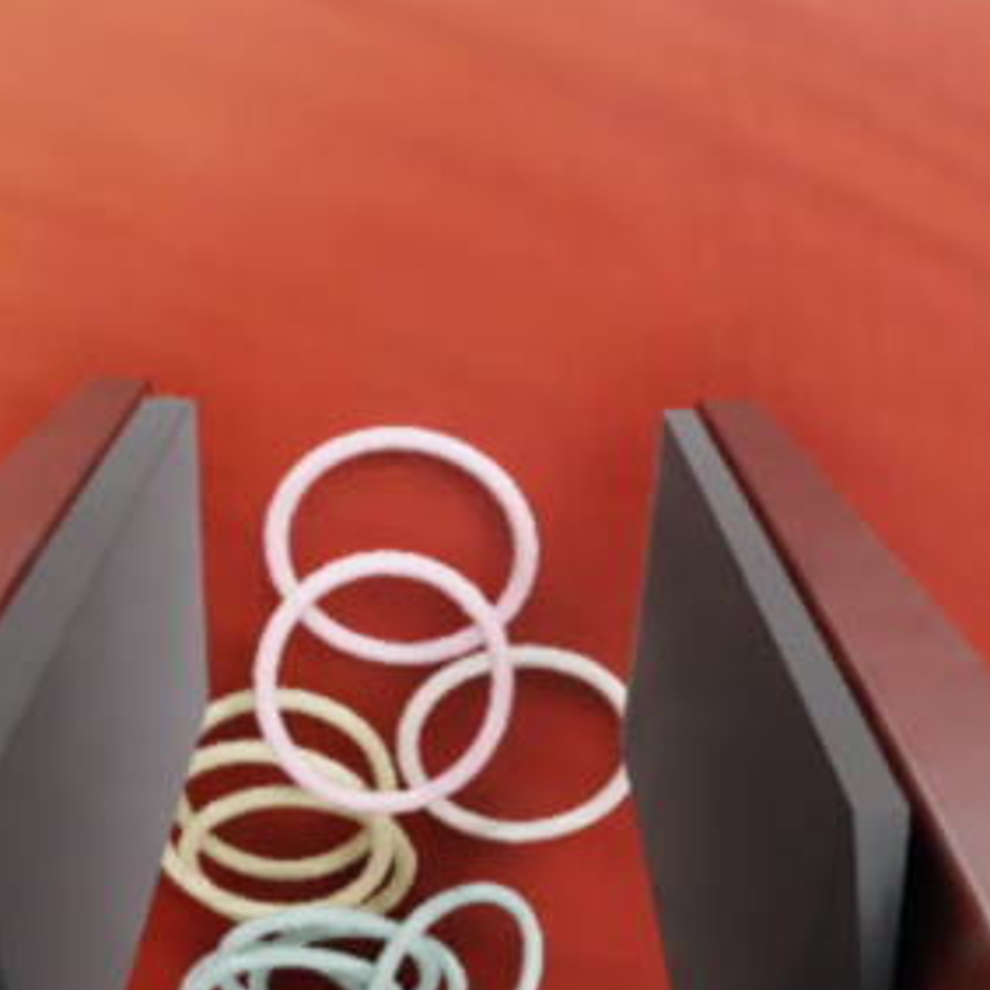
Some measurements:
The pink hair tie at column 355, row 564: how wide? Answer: 2.0 centimetres or so.
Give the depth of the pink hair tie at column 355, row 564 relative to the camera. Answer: The depth is 8.9 centimetres.
